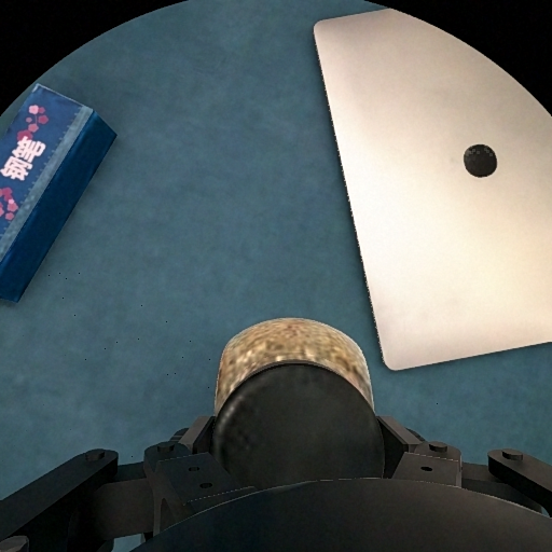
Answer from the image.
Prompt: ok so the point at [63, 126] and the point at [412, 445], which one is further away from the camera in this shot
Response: point at [63, 126]

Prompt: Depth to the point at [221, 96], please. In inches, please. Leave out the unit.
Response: 12.4

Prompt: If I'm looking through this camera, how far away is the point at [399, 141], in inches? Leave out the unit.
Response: 11.8

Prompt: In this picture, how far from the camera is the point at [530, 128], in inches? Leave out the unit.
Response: 11.8

